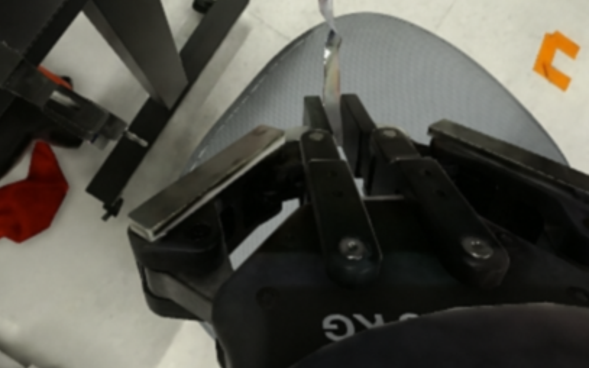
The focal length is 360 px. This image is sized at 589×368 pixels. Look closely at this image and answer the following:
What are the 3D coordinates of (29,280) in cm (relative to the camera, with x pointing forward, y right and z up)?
(86.3, -65.9, -23.6)

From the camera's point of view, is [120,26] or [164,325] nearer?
[120,26]

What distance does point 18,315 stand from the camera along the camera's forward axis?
0.86 meters

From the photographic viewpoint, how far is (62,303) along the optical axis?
880mm

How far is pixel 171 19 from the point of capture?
3.060 feet

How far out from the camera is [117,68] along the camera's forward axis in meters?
0.90

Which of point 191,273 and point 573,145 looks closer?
point 191,273

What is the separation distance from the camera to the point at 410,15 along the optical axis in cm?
107.5

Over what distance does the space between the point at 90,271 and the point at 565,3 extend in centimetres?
159.3

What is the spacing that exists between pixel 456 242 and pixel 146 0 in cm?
47.0

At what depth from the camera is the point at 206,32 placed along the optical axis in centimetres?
85.2

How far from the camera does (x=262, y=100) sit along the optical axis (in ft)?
1.44

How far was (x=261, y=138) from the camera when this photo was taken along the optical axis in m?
0.12

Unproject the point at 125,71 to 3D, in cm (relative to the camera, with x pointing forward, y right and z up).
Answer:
(90.8, -45.6, 30.2)

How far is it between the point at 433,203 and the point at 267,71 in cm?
39.8

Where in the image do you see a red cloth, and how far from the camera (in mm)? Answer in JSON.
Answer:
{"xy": [10, 220], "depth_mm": 815}

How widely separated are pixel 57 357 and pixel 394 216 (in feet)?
3.52

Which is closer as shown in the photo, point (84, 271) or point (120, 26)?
point (120, 26)
